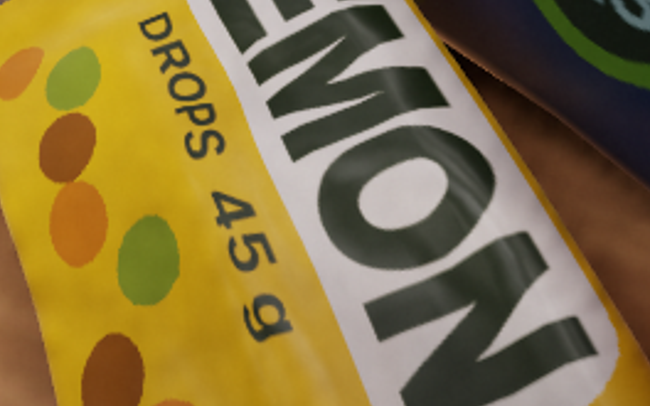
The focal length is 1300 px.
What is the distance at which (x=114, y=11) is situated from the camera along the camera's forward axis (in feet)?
0.449

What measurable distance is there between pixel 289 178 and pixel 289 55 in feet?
0.046

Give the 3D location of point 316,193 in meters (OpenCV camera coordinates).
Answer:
(-0.001, -0.001, 0.112)

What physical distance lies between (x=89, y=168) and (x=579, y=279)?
0.048 metres

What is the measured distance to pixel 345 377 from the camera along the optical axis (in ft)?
0.344

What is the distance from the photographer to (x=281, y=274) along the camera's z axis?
0.109 m

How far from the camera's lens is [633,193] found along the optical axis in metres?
0.148

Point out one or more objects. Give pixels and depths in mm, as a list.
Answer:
- yellow packet (225, 239): 111 mm

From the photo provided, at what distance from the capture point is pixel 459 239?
0.353ft

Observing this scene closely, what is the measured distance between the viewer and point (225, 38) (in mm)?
125

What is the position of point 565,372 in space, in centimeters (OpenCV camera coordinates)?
(1.8, 1.3, 10.0)

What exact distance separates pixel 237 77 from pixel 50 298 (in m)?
0.027

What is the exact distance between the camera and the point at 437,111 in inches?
4.47

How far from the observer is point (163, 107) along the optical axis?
122mm

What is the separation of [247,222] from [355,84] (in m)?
0.016
